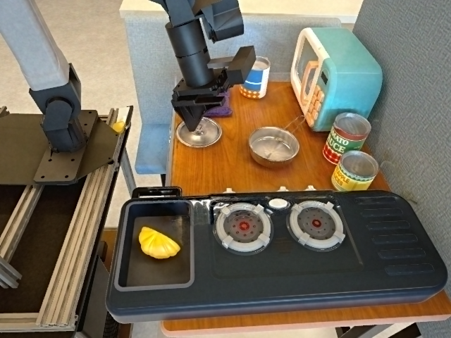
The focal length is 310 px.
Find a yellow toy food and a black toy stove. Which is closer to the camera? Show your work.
Yellow toy food: pixel (159, 249), depth ≈ 41.9 cm
Black toy stove: pixel (366, 229), depth ≈ 46.3 cm
Depths: 41.9 < 46.3
Closer to the camera: yellow toy food
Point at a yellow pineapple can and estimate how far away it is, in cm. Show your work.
Pixel: (365, 167)
Edge pixels: (336, 165), (371, 181)
Apparent size = √((371 − 336)² + (181 − 165)²) = 38 px
Actual size ≈ 6.4 cm
Distance = focal length × actual size ÷ apparent size = 310 × 6.4 ÷ 38 = 52.2 cm
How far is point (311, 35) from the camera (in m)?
0.651
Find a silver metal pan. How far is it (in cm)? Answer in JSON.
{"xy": [273, 152], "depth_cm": 62.4}
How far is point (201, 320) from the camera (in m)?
0.407
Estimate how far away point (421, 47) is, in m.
0.500
